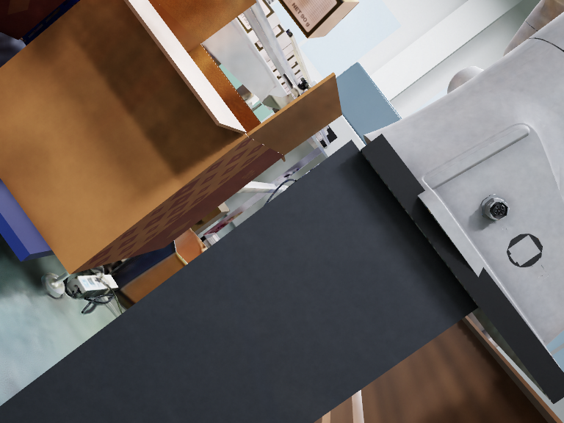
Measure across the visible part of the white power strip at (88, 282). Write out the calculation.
Actual span ≈ 6.7 cm
Edge pixels: (88, 275), (90, 296)
Span in pixels = √((90 − 88)² + (296 − 275)²) = 21 px
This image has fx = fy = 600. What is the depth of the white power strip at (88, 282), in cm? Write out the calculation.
Distance = focal length × actual span / span in pixels = 600 × 6.7 / 21 = 191.4 cm
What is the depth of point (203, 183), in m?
0.752
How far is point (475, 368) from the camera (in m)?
0.848
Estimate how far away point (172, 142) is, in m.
0.688
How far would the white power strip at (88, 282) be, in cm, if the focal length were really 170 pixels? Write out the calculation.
Distance = focal length × actual span / span in pixels = 170 × 6.7 / 21 = 54.2 cm
